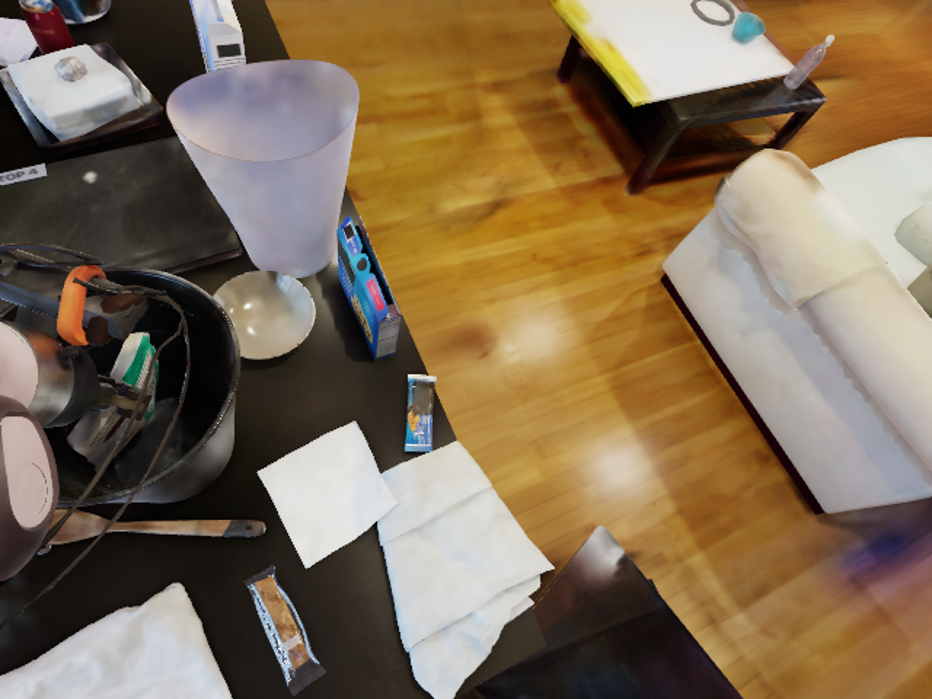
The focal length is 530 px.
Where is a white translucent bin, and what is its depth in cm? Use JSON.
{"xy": [255, 169], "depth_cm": 70.2}
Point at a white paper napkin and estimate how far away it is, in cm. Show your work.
Location: (329, 466)
Endpoints: (281, 519), (378, 469)
Size in the image = √((378 − 281)² + (519 − 469)²) = 109 px
True size ≈ 15.9 cm
Distance = focal length × true size / size in the image = 530 × 15.9 / 109 = 77.3 cm
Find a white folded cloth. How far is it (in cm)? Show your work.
Location: (447, 571)
Endpoints: (377, 478), (497, 640)
Size in the image = √((497 − 377)² + (640 − 478)²) = 202 px
True size ≈ 28.5 cm
Distance = focal length × true size / size in the image = 530 × 28.5 / 202 = 74.8 cm
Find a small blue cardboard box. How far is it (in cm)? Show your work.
Location: (358, 267)
Endpoints: (340, 225), (394, 355)
Size in the image = √((394 − 340)² + (355 − 225)²) = 141 px
True size ≈ 23.5 cm
Distance = focal length × true size / size in the image = 530 × 23.5 / 141 = 88.3 cm
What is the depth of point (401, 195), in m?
2.10
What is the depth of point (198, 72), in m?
1.17
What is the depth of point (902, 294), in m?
1.47
